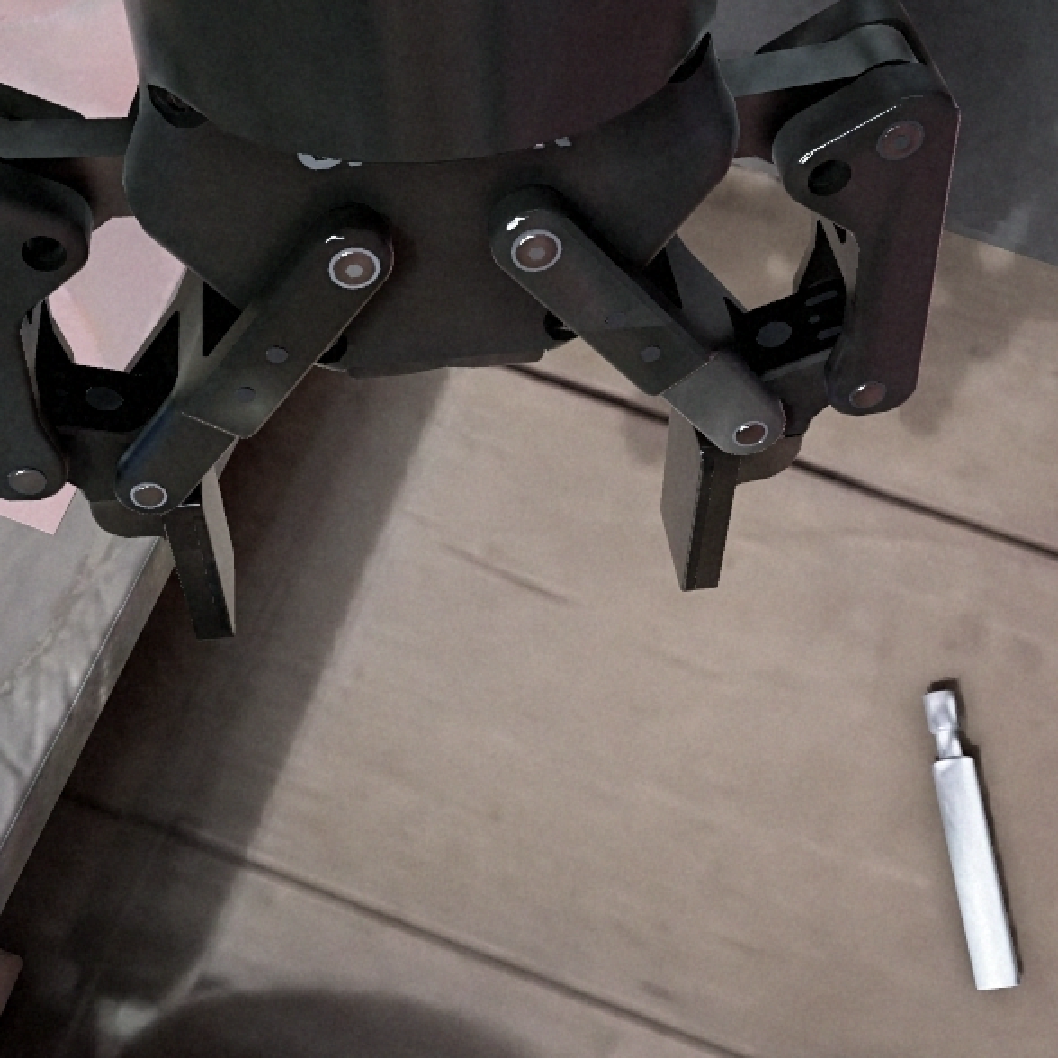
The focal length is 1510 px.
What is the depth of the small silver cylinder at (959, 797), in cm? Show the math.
Real size ≈ 8.6 cm
Edge pixels: (938, 691), (999, 987)
Size in the image = √((999 - 938)² + (987 - 691)²) = 302 px
Depth = focal length · real size / size in the image = 1510 · 8.6 / 302 = 43.0 cm
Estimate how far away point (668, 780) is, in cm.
45.7
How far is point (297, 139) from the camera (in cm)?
17.0
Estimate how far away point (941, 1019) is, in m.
0.436
